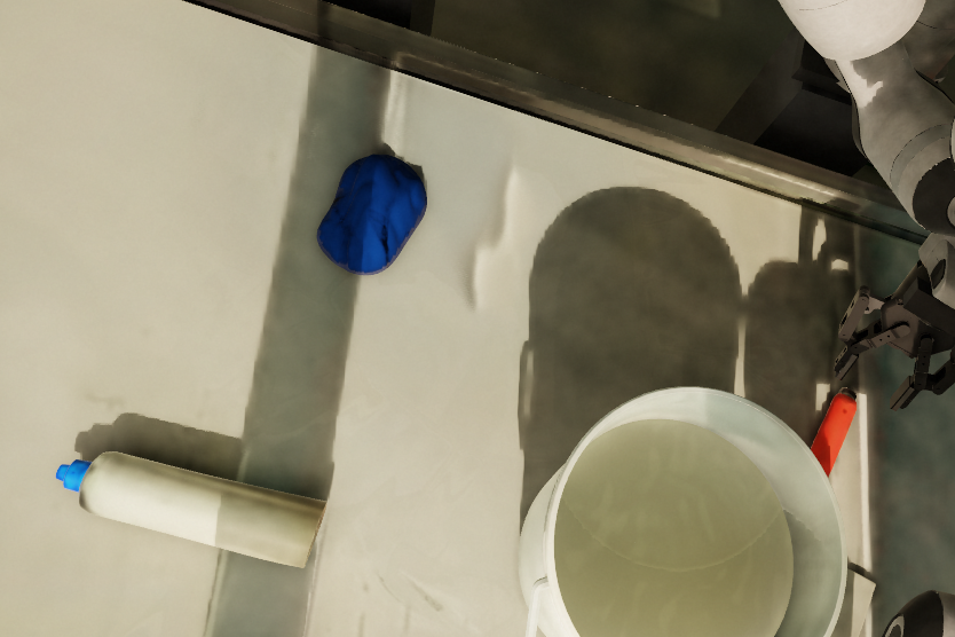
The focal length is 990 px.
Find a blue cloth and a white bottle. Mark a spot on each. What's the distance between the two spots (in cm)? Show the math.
Blue cloth: pixel (384, 191), depth ≈ 107.4 cm
White bottle: pixel (228, 523), depth ≈ 91.8 cm
Difference across the image ≈ 32.6 cm
Depth difference = 107.4 − 91.8 = 15.6 cm
Straight-line distance = √(difference across the image² + depth difference²) = √(32.6² + 15.6²) = 36.1 cm
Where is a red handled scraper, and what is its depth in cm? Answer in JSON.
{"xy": [846, 411], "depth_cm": 112.3}
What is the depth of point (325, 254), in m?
1.08
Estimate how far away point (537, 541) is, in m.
0.88
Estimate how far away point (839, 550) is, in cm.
81.5
